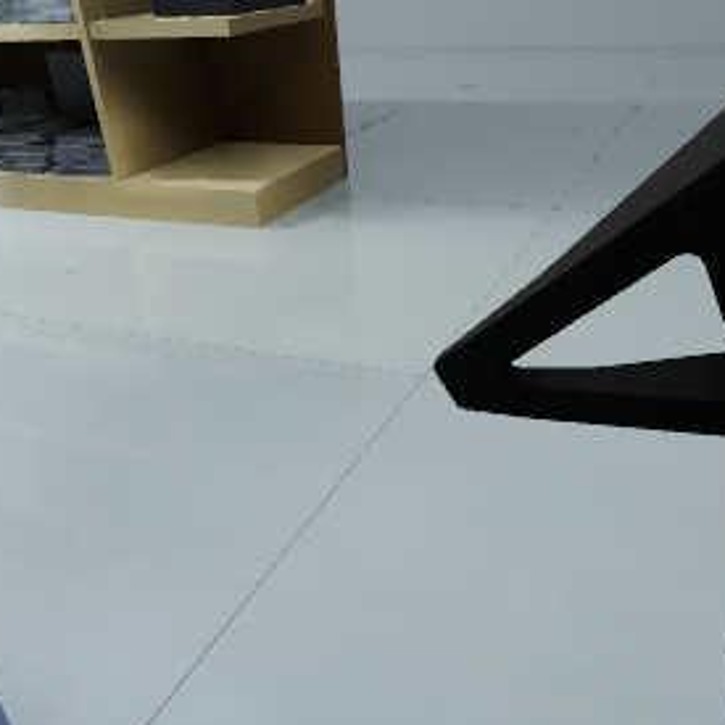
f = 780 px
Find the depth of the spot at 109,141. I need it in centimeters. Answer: 177.5 centimeters
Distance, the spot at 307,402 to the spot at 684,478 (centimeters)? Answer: 46.4 centimeters
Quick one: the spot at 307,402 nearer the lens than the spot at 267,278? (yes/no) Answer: yes
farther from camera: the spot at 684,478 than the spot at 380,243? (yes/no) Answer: no
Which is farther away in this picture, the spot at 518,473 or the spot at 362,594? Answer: the spot at 518,473
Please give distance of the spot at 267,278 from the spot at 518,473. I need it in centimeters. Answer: 73.3 centimeters
